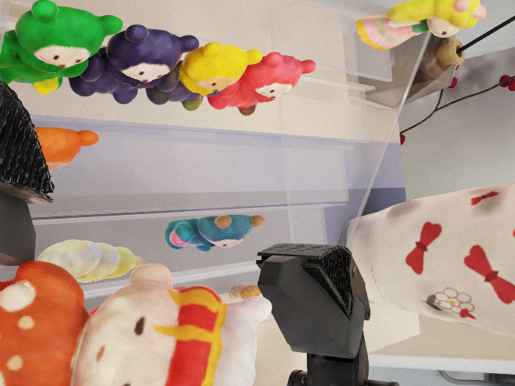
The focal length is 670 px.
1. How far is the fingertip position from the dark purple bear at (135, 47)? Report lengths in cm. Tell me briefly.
14.5 centimetres away.
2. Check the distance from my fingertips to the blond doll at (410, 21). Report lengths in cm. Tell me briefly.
It's 33.2 centimetres.
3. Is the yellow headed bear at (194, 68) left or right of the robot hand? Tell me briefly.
Right, as far as I can tell.
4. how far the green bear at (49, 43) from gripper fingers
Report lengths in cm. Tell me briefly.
roughly 12.3 centimetres
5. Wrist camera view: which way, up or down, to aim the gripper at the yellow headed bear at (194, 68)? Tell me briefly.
The gripper should go up.
